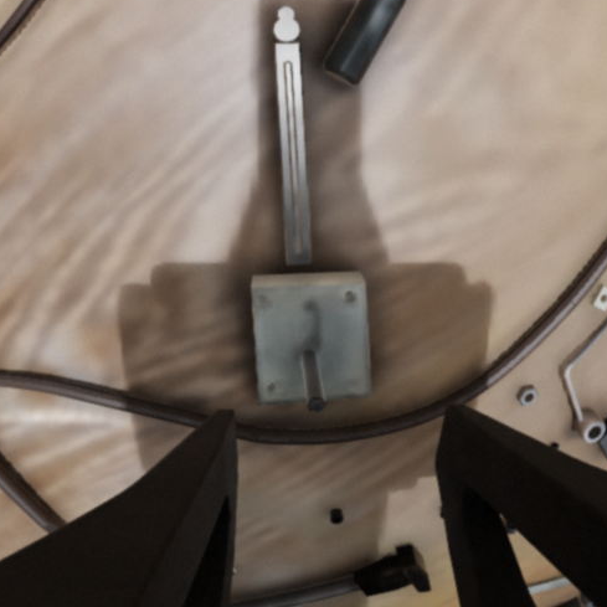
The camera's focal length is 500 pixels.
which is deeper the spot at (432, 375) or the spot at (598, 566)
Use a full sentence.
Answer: Looking at the spot at (432, 375) and the spot at (598, 566), the one further back is the spot at (432, 375).
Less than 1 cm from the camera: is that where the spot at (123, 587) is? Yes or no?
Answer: No
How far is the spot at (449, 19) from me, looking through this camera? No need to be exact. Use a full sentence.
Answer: The spot at (449, 19) lies at roughly 11 cm from the camera.
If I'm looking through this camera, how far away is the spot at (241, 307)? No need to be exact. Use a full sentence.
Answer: The spot at (241, 307) lies at roughly 13 cm from the camera.
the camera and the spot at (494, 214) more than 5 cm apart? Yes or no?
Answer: Yes
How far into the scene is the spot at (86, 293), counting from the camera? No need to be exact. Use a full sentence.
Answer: The distance between the lens and the spot at (86, 293) is 13 cm.
